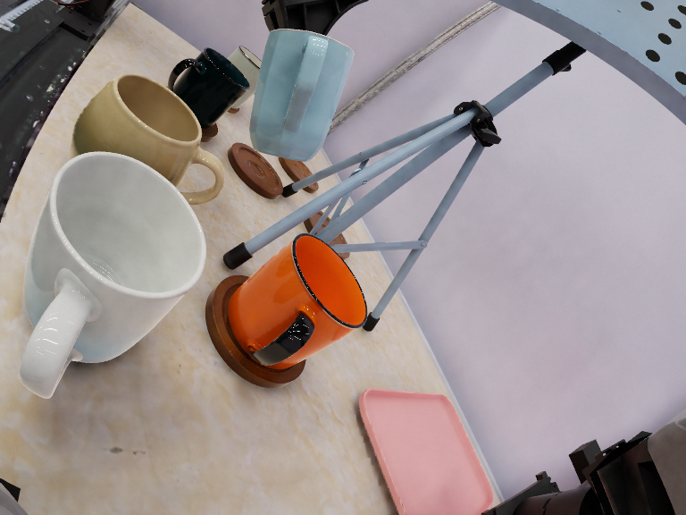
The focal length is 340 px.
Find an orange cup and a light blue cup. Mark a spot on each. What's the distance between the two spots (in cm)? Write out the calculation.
Orange cup: at (279, 317), depth ≈ 23.8 cm
Light blue cup: at (297, 101), depth ≈ 23.6 cm
Difference across the image ≈ 16.2 cm
Depth difference = 23.8 - 23.6 = 0.2 cm
Distance = sqrt(difference across the image^2 + depth difference^2) = sqrt(16.2^2 + 0.2^2) = 16.2 cm
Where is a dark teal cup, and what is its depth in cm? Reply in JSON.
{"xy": [204, 90], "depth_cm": 37.3}
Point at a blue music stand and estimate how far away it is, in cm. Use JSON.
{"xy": [622, 46], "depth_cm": 23.8}
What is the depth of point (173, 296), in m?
0.133
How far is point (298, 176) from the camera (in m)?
0.652
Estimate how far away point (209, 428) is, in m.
0.197
